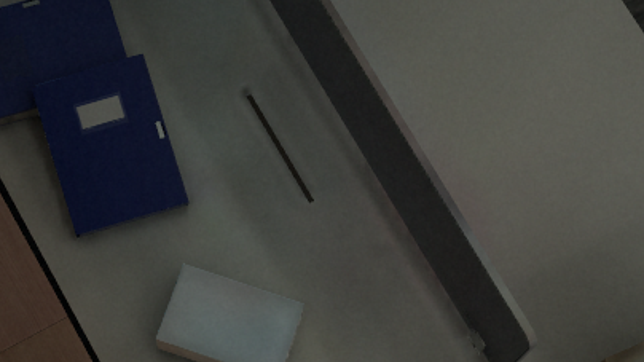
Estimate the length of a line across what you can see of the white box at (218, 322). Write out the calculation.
Real size ~ 25.3 cm
Edge pixels: (167, 305), (291, 346)
Size in the image = sqrt((291 - 167)**2 + (346 - 305)**2) = 131 px
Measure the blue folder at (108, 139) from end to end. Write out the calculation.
Real size ~ 31.9 cm
Edge pixels: (87, 70), (133, 221)
Size in the image = sqrt((133 - 87)**2 + (221 - 70)**2) = 158 px
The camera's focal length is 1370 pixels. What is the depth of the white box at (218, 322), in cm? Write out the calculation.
Distance from the camera = focal length * real size / size in the image = 1370 * 25.3 / 131 = 264.6 cm
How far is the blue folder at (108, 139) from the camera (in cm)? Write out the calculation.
Distance from the camera = focal length * real size / size in the image = 1370 * 31.9 / 158 = 276.6 cm
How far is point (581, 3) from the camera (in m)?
2.911
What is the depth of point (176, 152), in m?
2.815
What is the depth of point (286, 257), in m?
2.769
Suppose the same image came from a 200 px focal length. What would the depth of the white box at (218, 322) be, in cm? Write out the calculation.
Distance from the camera = focal length * real size / size in the image = 200 * 25.3 / 131 = 38.6 cm
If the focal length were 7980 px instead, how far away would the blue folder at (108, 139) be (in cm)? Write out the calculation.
Distance from the camera = focal length * real size / size in the image = 7980 * 31.9 / 158 = 1611.2 cm
